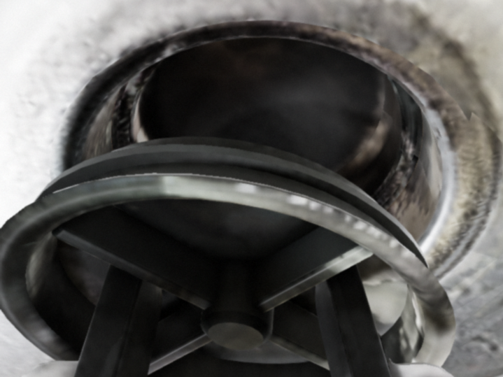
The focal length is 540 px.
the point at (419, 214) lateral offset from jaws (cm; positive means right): 5
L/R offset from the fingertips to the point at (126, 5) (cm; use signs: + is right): -2
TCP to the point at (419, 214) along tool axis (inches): 1
